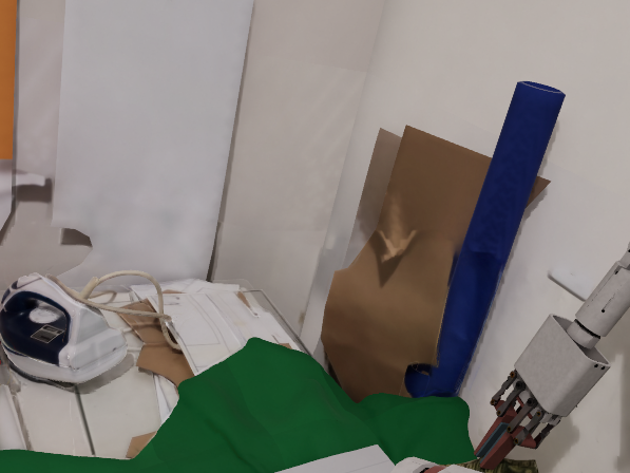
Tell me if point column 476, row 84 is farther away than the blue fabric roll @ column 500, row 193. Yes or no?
Yes
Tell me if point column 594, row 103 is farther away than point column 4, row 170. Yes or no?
No
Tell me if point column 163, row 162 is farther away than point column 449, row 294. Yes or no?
Yes
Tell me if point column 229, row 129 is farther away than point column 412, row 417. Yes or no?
Yes
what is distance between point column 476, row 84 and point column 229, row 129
48.2 cm
